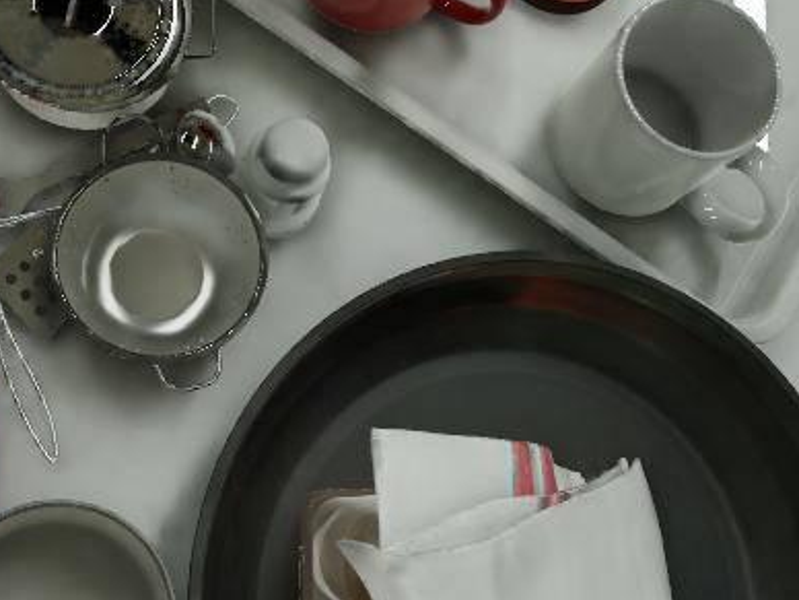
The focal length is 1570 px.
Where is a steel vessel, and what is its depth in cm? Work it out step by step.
Location: (174, 264)
Opposite edges: (66, 200), (257, 308)
Apparent span = sqrt((257 - 66)^2 + (308 - 200)^2) = 219 px
True span: about 9.6 cm
Depth = focal length * true span / apparent span = 1570 * 9.6 / 219 = 68.8 cm
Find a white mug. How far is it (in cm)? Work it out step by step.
Location: (709, 83)
Opposite edges: (572, 81), (770, 130)
Apparent span = sqrt((770 - 572)^2 + (130 - 81)^2) = 204 px
True span: about 9.9 cm
Depth = focal length * true span / apparent span = 1570 * 9.9 / 204 = 76.2 cm
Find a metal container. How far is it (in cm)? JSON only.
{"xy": [68, 596], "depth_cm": 68.5}
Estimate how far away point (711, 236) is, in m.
0.796
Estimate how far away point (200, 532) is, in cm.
64.7
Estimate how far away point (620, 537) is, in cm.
69.6
